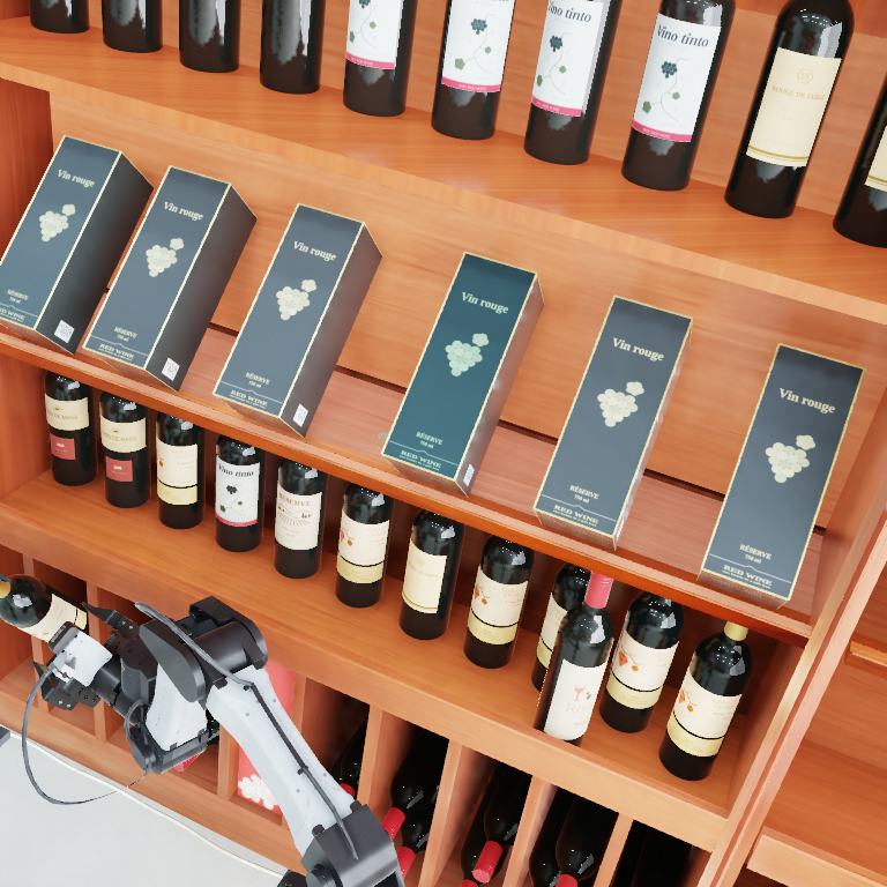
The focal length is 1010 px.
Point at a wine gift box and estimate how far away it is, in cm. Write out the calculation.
Pixel: (489, 353)
Edges: (422, 480), (509, 263)
Size in the image = sqrt((509 - 422)^2 + (480 - 263)^2) = 234 px
True size: about 27.7 cm
Depth = focal length * true size / size in the image = 1010 * 27.7 / 234 = 119.6 cm
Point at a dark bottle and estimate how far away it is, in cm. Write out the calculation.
Pixel: (709, 677)
Edges: (679, 690), (736, 712)
Size in the image = sqrt((736 - 679)^2 + (712 - 690)^2) = 61 px
True size: about 7.4 cm
Depth = focal length * true size / size in the image = 1010 * 7.4 / 61 = 122.5 cm
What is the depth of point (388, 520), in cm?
145.7
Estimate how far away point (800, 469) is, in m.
1.078
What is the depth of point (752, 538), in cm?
106.9
